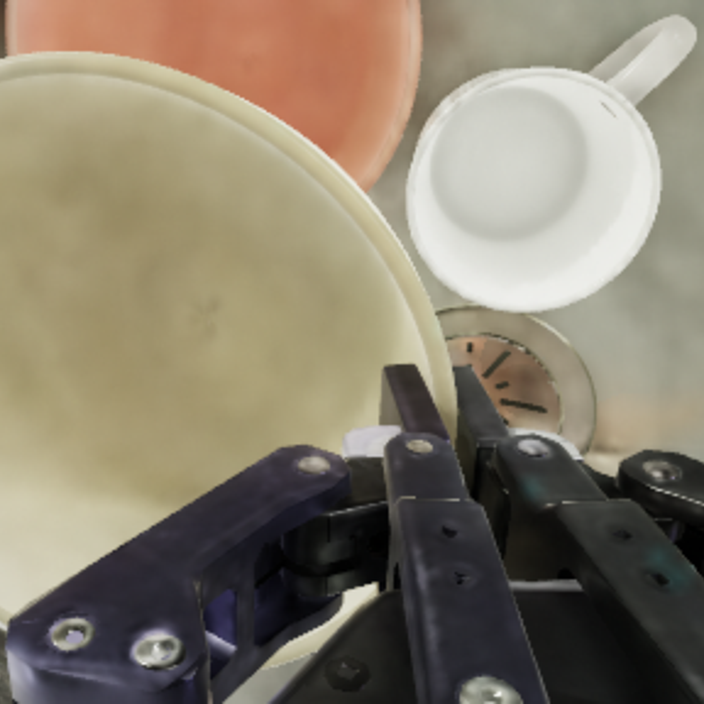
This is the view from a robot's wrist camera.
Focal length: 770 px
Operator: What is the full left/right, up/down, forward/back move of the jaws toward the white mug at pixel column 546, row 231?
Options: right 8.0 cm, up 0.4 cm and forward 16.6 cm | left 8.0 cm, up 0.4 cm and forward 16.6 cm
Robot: right 8.0 cm, up 0.4 cm and forward 16.6 cm
